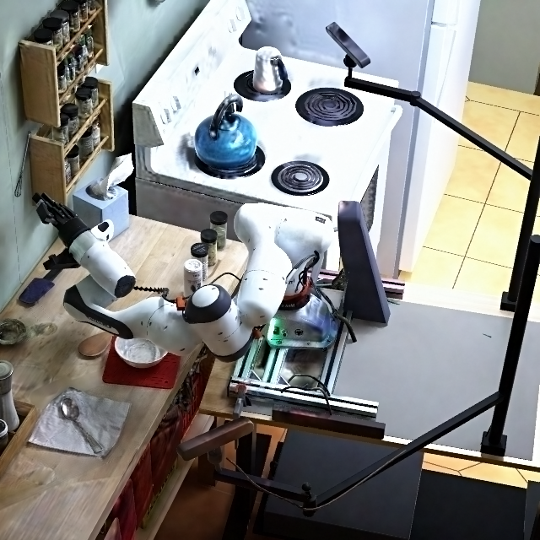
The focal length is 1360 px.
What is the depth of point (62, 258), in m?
3.473
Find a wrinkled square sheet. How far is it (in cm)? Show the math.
Pixel: (99, 412)
Edge pixels: (43, 412), (119, 433)
Apparent size = sqrt((119 - 43)^2 + (433 - 412)^2) = 79 px
Real size ≈ 20.5 cm
Distance = focal length * real size / apparent size = 1360 * 20.5 / 79 = 352.9 cm
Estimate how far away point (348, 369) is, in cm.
360.7
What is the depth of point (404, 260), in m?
5.130
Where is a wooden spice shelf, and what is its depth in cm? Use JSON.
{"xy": [43, 72], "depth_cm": 339.3}
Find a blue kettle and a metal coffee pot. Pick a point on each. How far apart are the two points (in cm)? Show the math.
Blue kettle: at (219, 146), depth ≈ 410.5 cm
Metal coffee pot: at (267, 77), depth ≈ 442.6 cm
Difference in the image plane ≈ 29.2 cm
Depth difference = 442.6 - 410.5 = 32.1 cm
Distance = sqrt(difference in the image plane^2 + depth difference^2) = sqrt(29.2^2 + 32.1^2) = 43.4 cm
